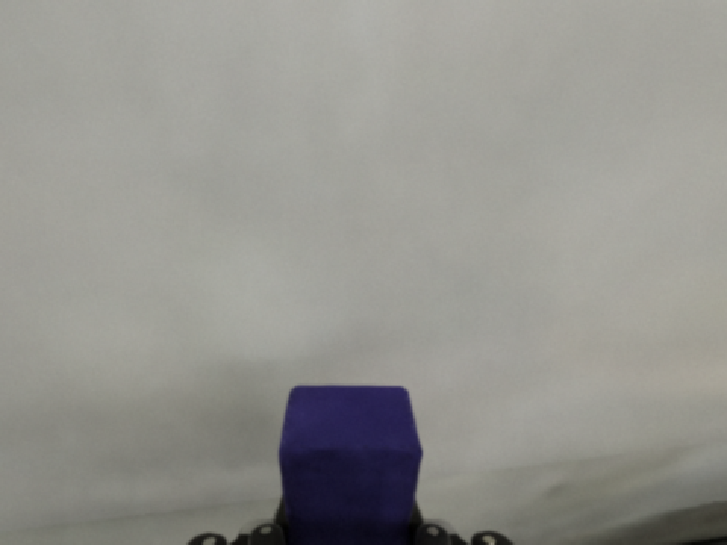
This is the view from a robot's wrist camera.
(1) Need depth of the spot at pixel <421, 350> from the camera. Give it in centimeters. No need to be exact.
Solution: 28 centimeters
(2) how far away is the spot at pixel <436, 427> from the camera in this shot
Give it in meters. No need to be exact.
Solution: 0.36 meters
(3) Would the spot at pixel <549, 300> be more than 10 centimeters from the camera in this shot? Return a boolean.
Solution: True
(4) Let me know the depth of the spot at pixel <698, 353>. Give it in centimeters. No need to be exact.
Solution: 35 centimeters
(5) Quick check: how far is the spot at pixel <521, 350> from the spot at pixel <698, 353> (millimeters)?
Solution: 202 millimeters
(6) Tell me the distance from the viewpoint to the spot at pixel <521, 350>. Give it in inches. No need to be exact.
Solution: 12 inches
